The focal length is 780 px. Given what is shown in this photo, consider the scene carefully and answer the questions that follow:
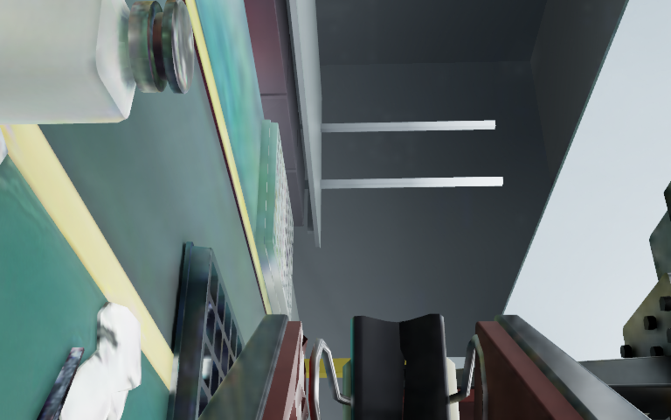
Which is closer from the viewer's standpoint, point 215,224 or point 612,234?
point 612,234

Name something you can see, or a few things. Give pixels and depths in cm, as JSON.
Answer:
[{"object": "binder clip", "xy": [383, 389], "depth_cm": 13.2}, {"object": "white tray", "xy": [276, 204], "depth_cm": 168.6}]

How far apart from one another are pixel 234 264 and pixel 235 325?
237 millimetres

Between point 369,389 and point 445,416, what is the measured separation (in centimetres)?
1.3

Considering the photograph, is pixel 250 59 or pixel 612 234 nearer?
pixel 612 234

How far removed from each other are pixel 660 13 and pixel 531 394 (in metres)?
0.679

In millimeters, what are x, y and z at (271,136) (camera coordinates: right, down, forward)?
(-142, -162, 1719)

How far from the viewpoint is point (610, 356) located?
1414 mm

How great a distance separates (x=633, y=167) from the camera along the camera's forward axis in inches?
34.78

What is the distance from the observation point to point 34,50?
12.39 inches

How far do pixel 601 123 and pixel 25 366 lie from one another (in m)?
0.607

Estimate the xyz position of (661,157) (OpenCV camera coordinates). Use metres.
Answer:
(0.364, -0.059, 0.866)

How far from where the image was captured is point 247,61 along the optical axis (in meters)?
1.517

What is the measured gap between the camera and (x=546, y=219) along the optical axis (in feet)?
3.228

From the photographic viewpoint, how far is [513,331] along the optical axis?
0.340ft

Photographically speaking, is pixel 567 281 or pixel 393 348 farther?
pixel 567 281

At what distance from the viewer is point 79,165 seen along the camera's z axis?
58.3 cm

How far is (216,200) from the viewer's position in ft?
3.826
